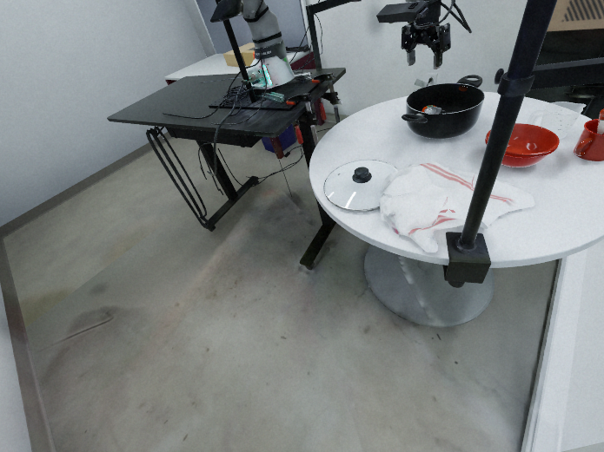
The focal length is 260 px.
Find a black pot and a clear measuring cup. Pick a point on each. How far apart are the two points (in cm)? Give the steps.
Black pot: pixel (473, 99), depth ~ 95.0 cm
Clear measuring cup: pixel (563, 117), depth ~ 74.7 cm
Difference across the image ~ 18.1 cm
Depth difference = 95.0 - 74.7 = 20.3 cm
Straight-line distance = sqrt(difference across the image**2 + depth difference**2) = sqrt(18.1**2 + 20.3**2) = 27.2 cm
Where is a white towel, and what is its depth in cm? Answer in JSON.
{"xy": [439, 199], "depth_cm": 67.3}
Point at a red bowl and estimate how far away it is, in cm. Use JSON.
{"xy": [520, 160], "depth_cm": 70.5}
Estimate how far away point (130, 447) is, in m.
1.082
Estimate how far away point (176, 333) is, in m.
1.407
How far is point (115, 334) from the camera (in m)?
1.485
